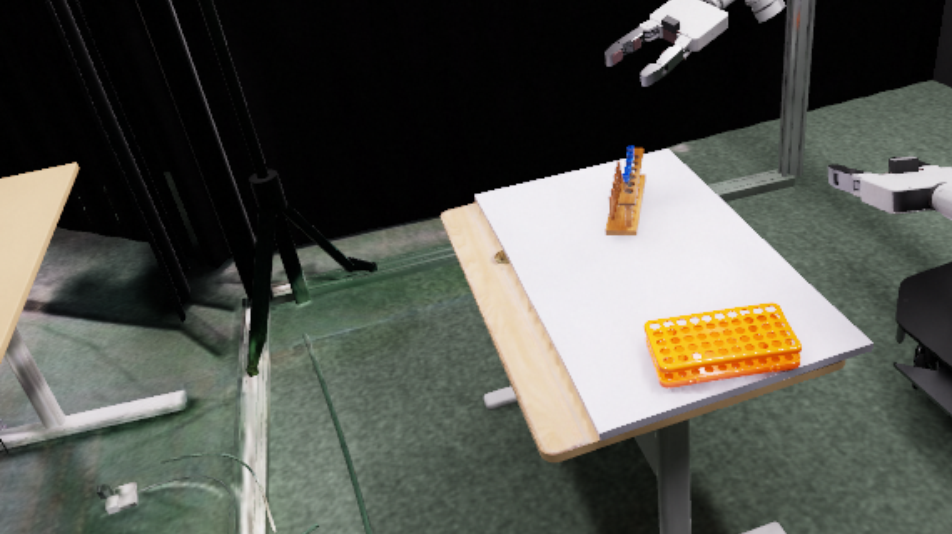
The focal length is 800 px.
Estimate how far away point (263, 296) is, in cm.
230.5
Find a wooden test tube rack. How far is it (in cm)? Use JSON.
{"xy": [618, 211], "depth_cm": 174.3}
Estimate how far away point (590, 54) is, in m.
2.901
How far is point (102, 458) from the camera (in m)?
2.105
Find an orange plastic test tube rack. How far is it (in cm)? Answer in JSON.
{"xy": [767, 334], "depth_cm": 135.9}
